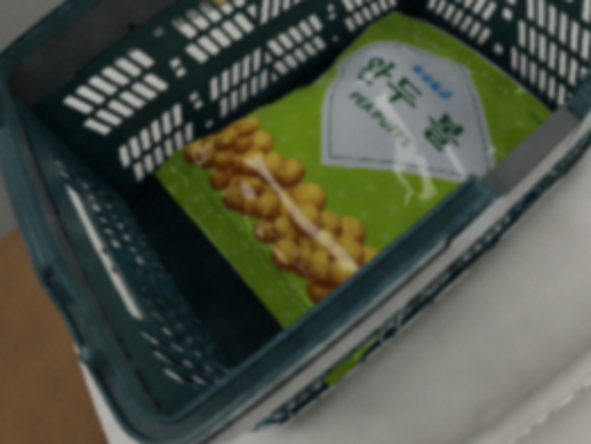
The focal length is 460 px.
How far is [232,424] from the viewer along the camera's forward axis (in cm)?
11.4

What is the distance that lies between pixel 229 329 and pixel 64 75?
0.178m

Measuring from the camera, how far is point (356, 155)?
0.242 m

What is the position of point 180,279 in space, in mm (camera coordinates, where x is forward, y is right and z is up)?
(296, -77, -38)

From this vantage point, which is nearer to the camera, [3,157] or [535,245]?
[3,157]

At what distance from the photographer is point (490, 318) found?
0.255 meters

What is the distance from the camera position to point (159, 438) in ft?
0.356

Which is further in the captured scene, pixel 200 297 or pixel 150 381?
pixel 200 297

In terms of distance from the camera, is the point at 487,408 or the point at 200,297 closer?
the point at 487,408

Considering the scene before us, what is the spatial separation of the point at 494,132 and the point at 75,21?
0.795ft

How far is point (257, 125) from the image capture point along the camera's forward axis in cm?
26.4

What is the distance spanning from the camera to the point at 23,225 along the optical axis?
13.2 cm

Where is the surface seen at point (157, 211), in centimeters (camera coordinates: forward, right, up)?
(32.0, -10.0, 0.7)

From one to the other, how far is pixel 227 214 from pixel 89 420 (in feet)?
2.374

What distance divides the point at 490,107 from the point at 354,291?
0.657ft

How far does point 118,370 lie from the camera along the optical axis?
0.116 m

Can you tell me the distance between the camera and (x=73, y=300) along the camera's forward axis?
12.8 centimetres
